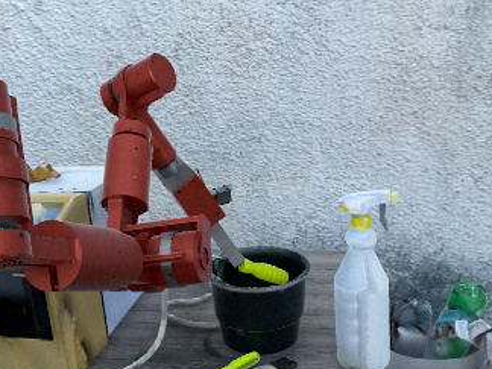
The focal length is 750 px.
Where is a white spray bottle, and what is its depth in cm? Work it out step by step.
Position in the image: (363, 281)
Endpoints: (334, 301), (388, 299)
Apparent size = √((388 - 334)² + (301 - 299)²) = 54 px
Physical size ≈ 7.8 cm
Depth = focal length · physical size / apparent size = 750 · 7.8 / 54 = 108.3 cm
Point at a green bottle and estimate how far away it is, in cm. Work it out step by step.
Position in the image: (469, 299)
Endpoints: (449, 294), (485, 308)
Apparent size = √((485 - 449)² + (308 - 294)²) = 39 px
Physical size ≈ 9.2 cm
Depth = focal length · physical size / apparent size = 750 · 9.2 / 39 = 176.9 cm
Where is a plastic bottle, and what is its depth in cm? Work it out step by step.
Position in the image: (406, 327)
Endpoints: (391, 324), (429, 330)
Apparent size = √((429 - 391)² + (330 - 324)²) = 38 px
Physical size ≈ 9.3 cm
Depth = focal length · physical size / apparent size = 750 · 9.3 / 38 = 183.6 cm
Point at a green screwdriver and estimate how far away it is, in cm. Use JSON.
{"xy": [245, 266], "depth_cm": 116.1}
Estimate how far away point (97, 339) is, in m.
1.241
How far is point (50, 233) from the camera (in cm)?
68.9
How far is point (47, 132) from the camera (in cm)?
214.3
